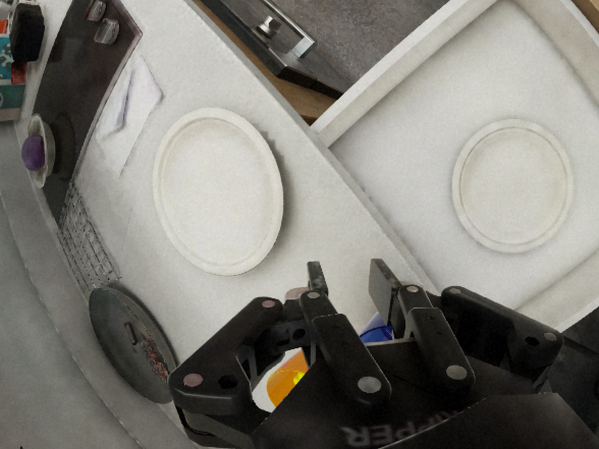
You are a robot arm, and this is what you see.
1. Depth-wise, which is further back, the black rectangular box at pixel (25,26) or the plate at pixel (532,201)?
the black rectangular box
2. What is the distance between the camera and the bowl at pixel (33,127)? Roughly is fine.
48 centimeters
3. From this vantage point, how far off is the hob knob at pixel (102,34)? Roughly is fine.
33 centimeters
